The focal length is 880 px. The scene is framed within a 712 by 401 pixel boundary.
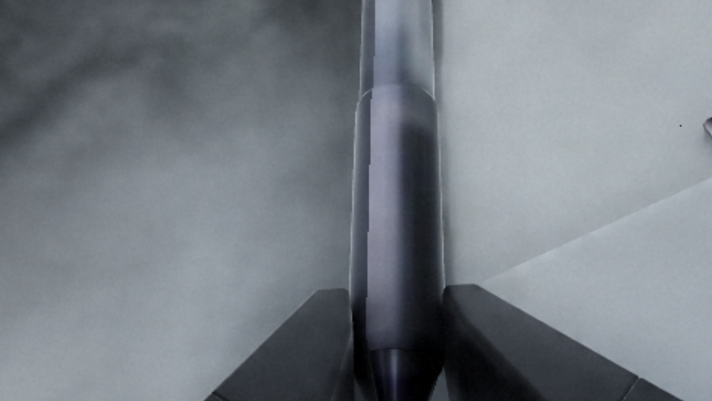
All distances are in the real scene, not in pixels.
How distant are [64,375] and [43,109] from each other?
50 mm

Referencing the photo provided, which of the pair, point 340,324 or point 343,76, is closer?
point 340,324

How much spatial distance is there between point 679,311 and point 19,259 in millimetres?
97

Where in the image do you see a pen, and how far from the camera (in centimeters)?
(398,137), 12.3 centimeters

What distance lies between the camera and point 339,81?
0.506 feet

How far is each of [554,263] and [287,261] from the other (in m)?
0.039

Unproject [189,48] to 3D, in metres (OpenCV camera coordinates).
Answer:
(-0.030, -0.027, 0.159)

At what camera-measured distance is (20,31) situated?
0.527 ft

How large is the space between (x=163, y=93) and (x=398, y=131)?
0.161 ft

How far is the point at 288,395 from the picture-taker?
7.6cm

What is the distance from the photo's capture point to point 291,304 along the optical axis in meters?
0.128

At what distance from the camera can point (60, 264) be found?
132 millimetres

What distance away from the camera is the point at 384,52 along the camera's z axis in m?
0.134

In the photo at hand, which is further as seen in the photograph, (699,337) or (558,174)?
(558,174)

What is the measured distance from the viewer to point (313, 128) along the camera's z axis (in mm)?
148

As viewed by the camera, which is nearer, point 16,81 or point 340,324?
point 340,324

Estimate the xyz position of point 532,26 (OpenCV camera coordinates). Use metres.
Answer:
(0.032, -0.032, 0.163)

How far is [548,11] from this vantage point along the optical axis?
0.541 ft
